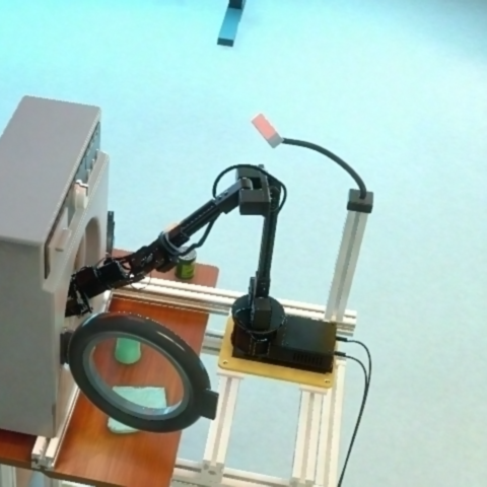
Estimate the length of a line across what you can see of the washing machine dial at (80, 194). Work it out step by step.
Physical span ≈ 4.0 cm
Edges: (78, 207), (82, 183)
Span in pixels = √((82 - 78)² + (207 - 183)²) = 24 px
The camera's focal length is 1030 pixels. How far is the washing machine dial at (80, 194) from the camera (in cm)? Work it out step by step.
Distance = focal length × physical span / span in pixels = 1030 × 4.0 / 24 = 171.7 cm
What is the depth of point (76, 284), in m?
1.85
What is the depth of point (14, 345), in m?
1.66
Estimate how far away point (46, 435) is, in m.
1.79
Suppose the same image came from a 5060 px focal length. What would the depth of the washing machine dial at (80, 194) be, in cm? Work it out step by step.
Distance = focal length × physical span / span in pixels = 5060 × 4.0 / 24 = 843.3 cm
